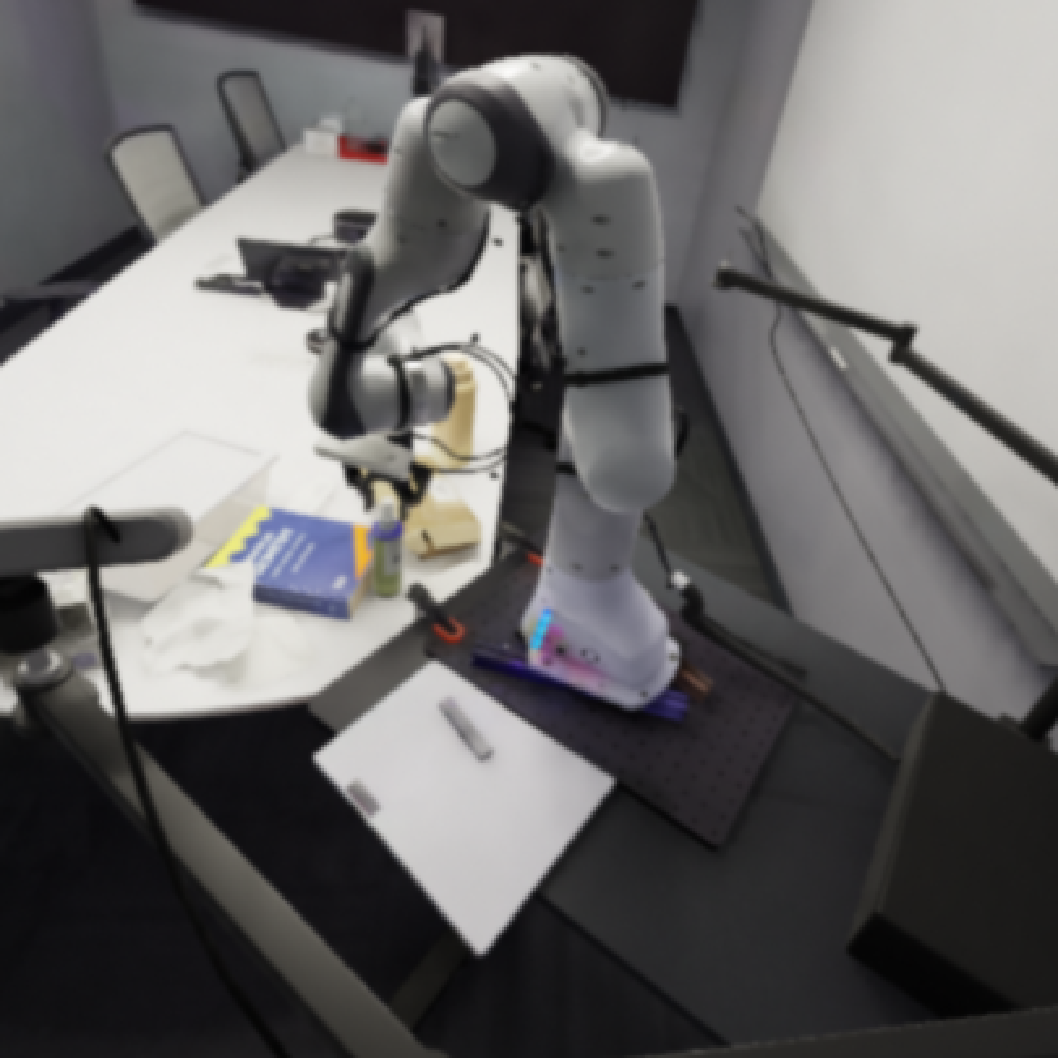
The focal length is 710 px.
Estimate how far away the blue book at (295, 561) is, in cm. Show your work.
True size ≈ 25.1 cm
Edges: (222, 547), (370, 576)
Apparent size = √((370 − 222)² + (576 − 547)²) = 151 px
Distance = focal length × true size ÷ apparent size = 710 × 25.1 ÷ 151 = 118.0 cm
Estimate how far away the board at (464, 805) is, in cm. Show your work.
True size ≈ 28.5 cm
Edges: (355, 722), (548, 869)
Apparent size = √((548 − 355)² + (869 − 722)²) = 243 px
Distance = focal length × true size ÷ apparent size = 710 × 28.5 ÷ 243 = 83.3 cm
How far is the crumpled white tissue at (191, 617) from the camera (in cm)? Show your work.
True size ≈ 16.6 cm
Edges: (141, 625), (253, 608)
Apparent size = √((253 − 141)² + (625 − 608)²) = 113 px
Distance = focal length × true size ÷ apparent size = 710 × 16.6 ÷ 113 = 104.3 cm
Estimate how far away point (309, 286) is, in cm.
207.6
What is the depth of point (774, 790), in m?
0.897
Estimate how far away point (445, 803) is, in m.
0.791
